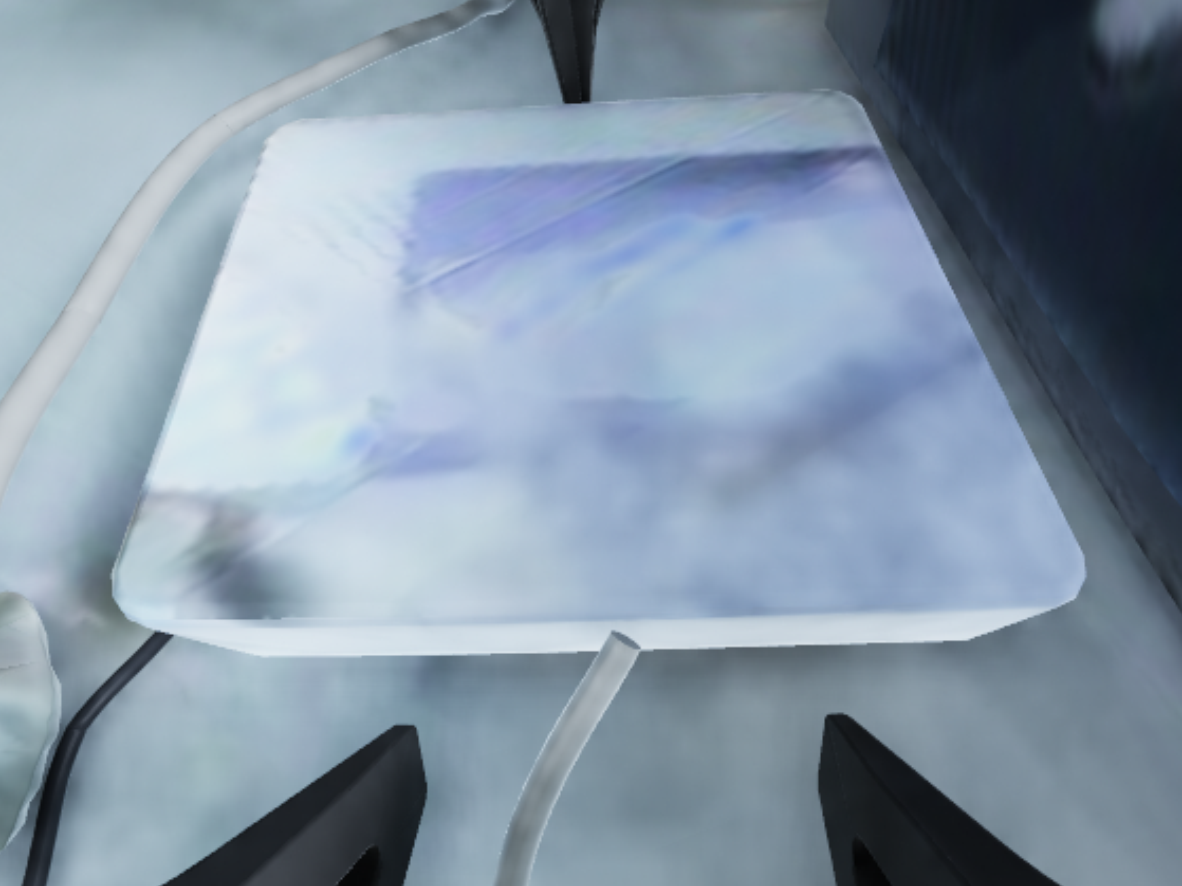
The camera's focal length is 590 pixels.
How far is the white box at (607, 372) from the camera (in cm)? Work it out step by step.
Real span ≈ 13.8 cm
Edge pixels: (177, 385), (987, 362)
Apparent span = √((987 − 177)² + (385 − 362)²) = 810 px
Distance = focal length × real span ÷ apparent span = 590 × 13.8 ÷ 810 = 10.1 cm
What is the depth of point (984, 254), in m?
0.158
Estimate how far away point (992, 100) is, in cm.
13.4
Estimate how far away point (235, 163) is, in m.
0.180
